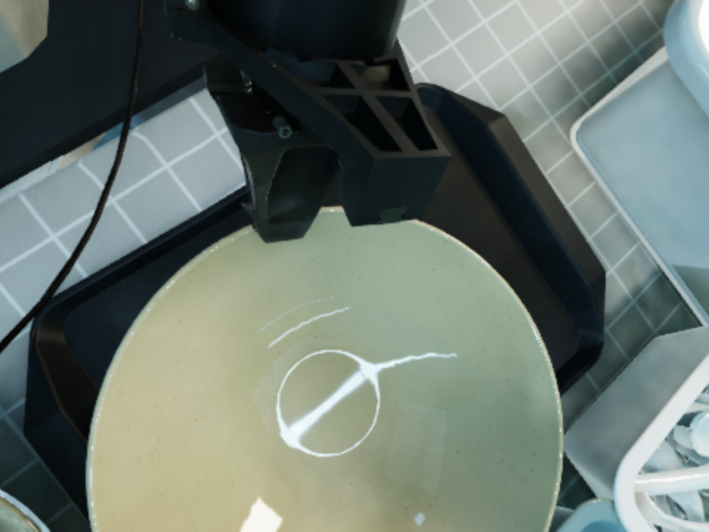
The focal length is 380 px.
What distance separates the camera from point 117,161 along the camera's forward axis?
246mm

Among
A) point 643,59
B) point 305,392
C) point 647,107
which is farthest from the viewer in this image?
point 643,59

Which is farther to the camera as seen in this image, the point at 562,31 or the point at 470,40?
the point at 562,31

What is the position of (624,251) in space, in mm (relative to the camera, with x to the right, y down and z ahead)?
(277, -14, 401)

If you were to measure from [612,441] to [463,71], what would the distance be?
0.349 metres

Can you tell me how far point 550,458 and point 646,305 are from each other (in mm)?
290

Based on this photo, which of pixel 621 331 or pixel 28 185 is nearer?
pixel 28 185

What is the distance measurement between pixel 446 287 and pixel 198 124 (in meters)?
0.240

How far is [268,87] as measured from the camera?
0.095 meters

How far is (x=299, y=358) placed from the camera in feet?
0.799

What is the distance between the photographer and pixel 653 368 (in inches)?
13.77

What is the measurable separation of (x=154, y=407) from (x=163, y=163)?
200 mm

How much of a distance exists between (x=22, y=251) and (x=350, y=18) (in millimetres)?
303

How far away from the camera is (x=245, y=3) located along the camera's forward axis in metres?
0.093

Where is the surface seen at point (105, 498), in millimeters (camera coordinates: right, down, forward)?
(-104, 97, 156)

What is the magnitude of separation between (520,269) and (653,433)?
15.5 cm

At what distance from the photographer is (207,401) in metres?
0.210

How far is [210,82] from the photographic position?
0.129 meters

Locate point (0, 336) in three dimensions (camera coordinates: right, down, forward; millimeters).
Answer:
(-251, 50, 263)

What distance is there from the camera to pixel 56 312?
0.263 metres

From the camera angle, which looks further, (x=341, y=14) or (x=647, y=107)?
(x=647, y=107)

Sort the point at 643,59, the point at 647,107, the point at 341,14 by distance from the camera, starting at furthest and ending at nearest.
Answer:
the point at 643,59, the point at 647,107, the point at 341,14

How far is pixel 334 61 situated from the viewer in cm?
10.0
